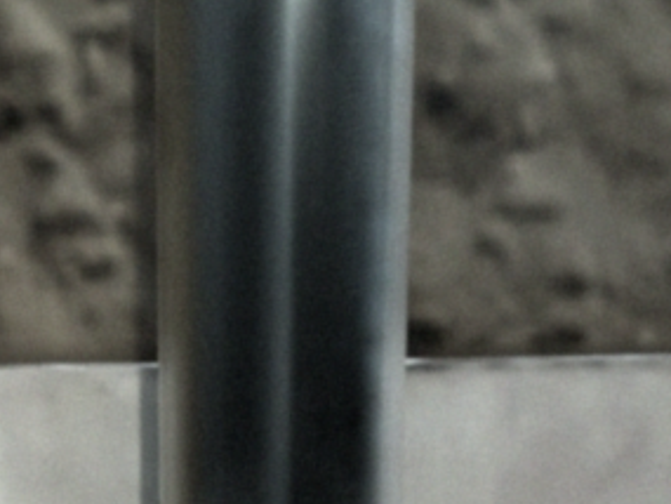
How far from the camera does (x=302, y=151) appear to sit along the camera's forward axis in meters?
0.130

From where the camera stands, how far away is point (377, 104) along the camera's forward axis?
0.137 metres

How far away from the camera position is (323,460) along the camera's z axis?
0.132 metres

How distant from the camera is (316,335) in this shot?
13.1cm

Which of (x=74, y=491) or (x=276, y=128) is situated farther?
(x=74, y=491)

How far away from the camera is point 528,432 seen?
0.200 meters

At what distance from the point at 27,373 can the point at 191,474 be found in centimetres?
7.4

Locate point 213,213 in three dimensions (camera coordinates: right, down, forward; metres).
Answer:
(-0.022, -0.007, 0.132)

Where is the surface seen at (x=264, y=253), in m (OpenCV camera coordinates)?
(-0.013, 0.000, 0.130)

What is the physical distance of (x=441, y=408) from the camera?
19.7cm

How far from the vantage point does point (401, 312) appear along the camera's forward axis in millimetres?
146

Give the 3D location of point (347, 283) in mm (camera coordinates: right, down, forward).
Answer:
(2, 6, 134)

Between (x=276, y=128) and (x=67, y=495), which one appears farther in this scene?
(x=67, y=495)

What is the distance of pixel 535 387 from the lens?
0.200 metres

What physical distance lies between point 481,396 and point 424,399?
1.5 centimetres

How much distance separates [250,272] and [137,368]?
0.242ft

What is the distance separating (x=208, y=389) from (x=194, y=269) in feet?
0.075

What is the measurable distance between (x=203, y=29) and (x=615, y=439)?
0.152m

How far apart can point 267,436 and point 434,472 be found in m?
0.082

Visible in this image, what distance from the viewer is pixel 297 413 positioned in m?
0.131
